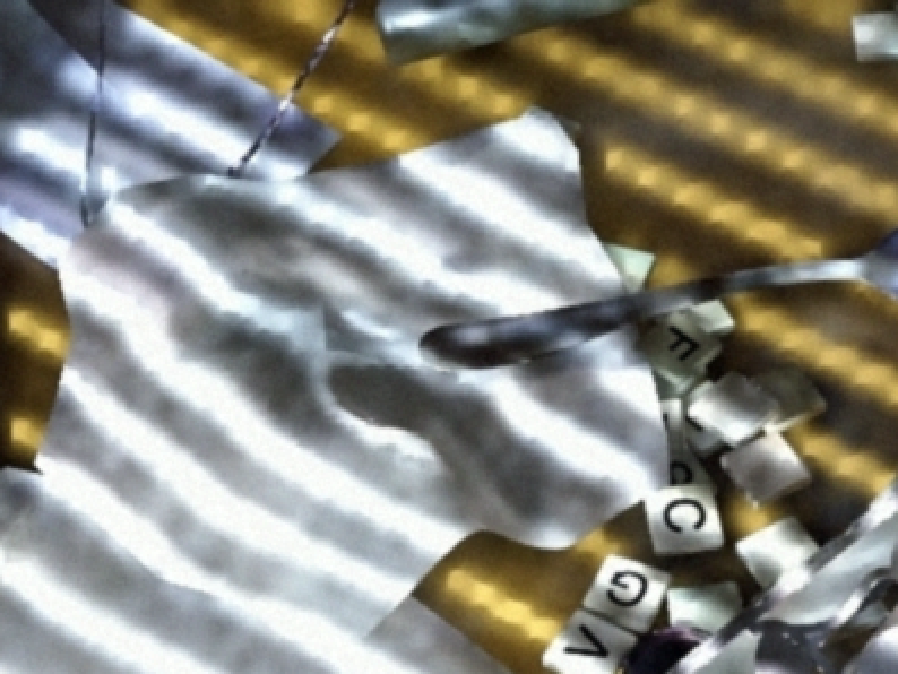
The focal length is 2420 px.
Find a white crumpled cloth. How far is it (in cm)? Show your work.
Location: (261, 408)
Opposite edges: (39, 449), (635, 343)
Size in the image = √((635 - 39)² + (449 - 343)²) = 605 px
True size ≈ 17.1 cm
Distance from the camera = focal length · true size / size in the image = 2420 · 17.1 / 605 = 68.4 cm
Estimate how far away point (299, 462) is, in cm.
64.4
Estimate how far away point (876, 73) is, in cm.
75.0
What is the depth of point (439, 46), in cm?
76.0
